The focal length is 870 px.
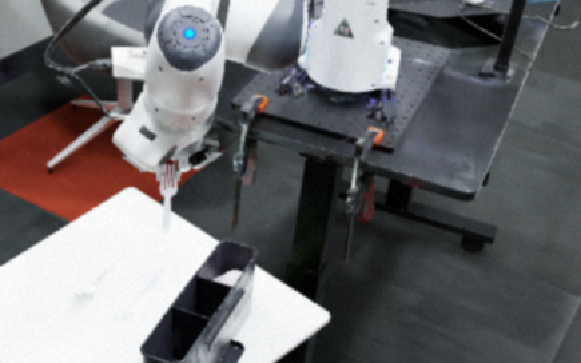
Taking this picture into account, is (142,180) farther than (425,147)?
Yes

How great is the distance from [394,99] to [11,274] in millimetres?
719

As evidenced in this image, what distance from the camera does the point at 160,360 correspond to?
1060mm

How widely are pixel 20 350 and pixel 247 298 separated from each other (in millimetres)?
327

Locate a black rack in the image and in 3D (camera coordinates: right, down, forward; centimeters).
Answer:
(203, 312), at (-12.4, 18.7, 123.1)

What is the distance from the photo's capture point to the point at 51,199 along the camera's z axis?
261.7 cm

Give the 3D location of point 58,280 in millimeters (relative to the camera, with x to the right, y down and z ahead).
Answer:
(-356, 152, 1324)

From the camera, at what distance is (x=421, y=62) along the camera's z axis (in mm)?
1758

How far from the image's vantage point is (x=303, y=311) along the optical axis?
1.327 m

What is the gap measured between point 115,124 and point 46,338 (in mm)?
1854

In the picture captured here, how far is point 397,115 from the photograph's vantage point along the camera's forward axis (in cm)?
156.6

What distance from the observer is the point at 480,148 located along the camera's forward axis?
59.94 inches

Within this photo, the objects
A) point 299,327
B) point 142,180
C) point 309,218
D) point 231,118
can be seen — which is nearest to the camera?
point 299,327

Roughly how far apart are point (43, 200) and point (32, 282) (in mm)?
1343

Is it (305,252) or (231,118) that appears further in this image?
(305,252)

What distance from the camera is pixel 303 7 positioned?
1.007m

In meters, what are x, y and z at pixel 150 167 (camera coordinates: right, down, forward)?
(-0.164, -0.016, 1.017)

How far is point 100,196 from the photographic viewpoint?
2.656 metres
